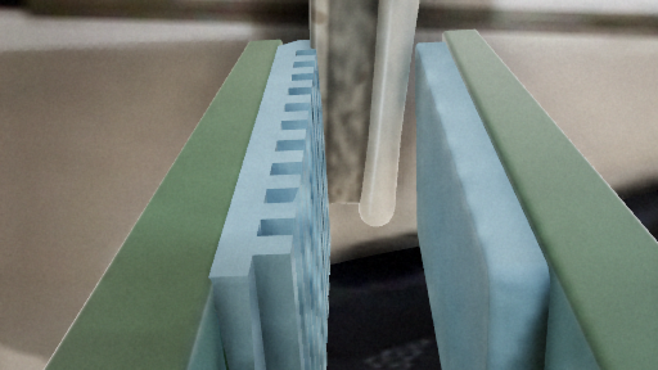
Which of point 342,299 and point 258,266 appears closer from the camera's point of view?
point 258,266

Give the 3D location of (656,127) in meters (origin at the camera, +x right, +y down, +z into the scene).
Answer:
(0.043, -0.008, 0.101)

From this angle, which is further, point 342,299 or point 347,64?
point 342,299

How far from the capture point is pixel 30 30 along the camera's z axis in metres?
0.087

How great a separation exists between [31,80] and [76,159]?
15 mm

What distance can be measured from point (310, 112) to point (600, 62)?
0.046 meters

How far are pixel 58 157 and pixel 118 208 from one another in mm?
13

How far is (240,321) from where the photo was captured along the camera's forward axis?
38mm

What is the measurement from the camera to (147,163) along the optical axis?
0.106m

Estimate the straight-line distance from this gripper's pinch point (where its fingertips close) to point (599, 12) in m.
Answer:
0.030

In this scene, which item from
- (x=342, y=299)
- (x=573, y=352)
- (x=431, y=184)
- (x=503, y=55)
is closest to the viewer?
(x=573, y=352)

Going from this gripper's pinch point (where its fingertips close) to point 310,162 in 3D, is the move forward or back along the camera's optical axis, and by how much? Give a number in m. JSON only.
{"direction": "back", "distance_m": 0.025}

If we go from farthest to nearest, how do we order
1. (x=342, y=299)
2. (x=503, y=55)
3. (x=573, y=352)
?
(x=342, y=299) → (x=503, y=55) → (x=573, y=352)

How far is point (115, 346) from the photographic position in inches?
1.31

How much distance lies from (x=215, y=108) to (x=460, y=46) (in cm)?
2.6

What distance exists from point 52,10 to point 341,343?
75 millimetres

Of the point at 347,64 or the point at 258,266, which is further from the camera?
the point at 347,64

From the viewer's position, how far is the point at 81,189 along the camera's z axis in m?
0.110

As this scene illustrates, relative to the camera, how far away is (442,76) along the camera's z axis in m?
0.068

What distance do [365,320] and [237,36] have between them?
0.188 feet

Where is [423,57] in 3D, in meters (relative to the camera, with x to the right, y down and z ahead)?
(0.009, -0.012, 0.073)

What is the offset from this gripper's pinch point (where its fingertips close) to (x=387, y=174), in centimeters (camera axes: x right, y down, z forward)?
(0.3, 0.3, 0.6)

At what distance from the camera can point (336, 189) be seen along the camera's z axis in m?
0.094

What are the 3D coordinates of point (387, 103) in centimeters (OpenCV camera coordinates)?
(0.6, -0.9, 8.1)

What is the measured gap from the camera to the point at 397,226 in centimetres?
11.8

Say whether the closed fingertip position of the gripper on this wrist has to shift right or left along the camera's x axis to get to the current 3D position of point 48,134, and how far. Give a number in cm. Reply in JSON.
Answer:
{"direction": "left", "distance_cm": 4.2}

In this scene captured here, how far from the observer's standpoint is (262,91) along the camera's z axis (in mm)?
64
